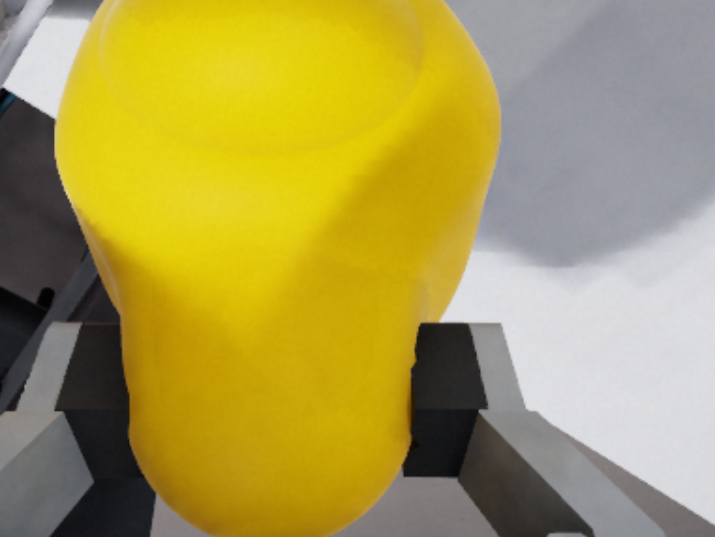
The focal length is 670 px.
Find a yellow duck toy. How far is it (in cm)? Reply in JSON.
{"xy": [233, 245], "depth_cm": 8.5}
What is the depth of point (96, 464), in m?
0.097
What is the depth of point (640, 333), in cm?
38.5
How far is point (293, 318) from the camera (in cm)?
8.3
